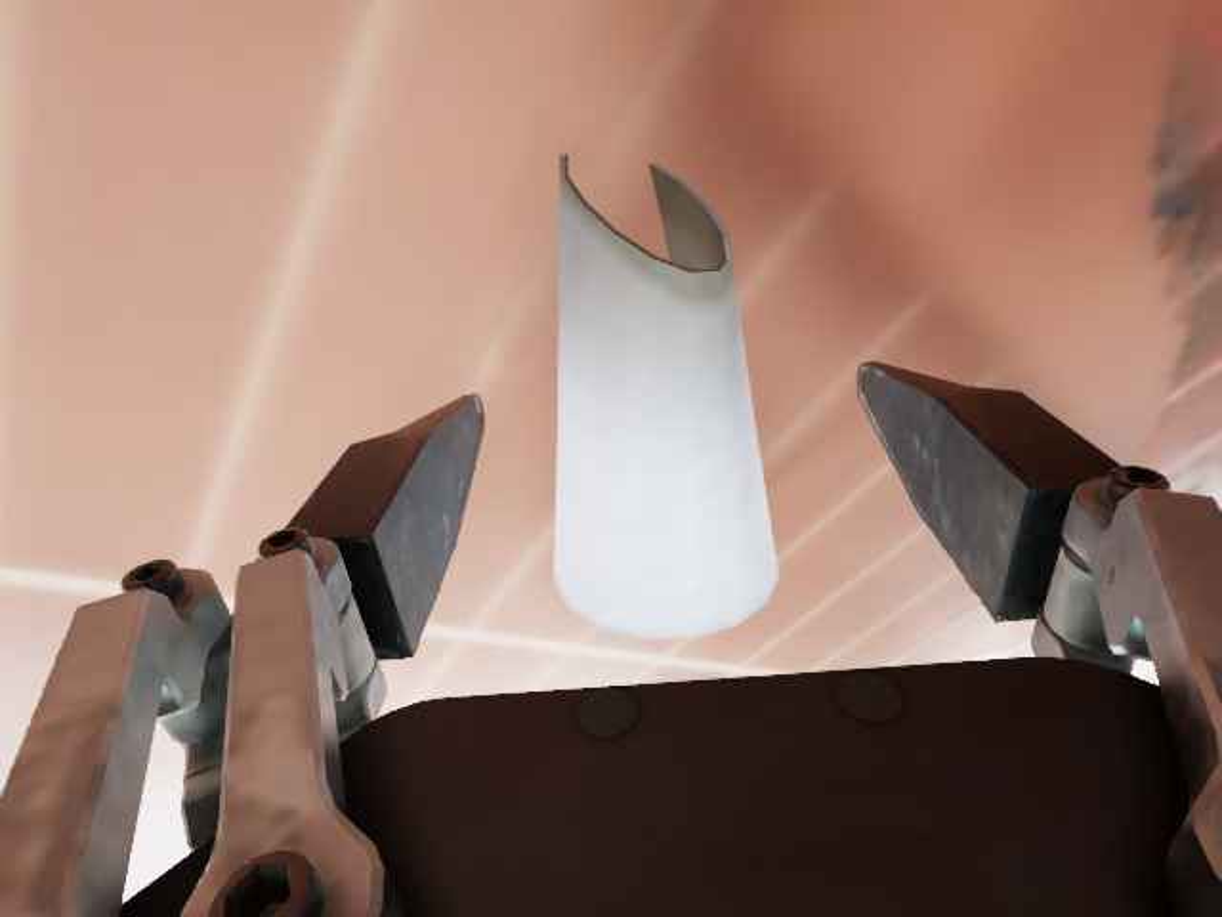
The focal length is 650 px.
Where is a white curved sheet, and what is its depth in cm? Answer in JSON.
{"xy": [690, 564], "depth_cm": 13.7}
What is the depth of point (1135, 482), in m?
0.066
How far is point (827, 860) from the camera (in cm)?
3.9
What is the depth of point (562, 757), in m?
0.047
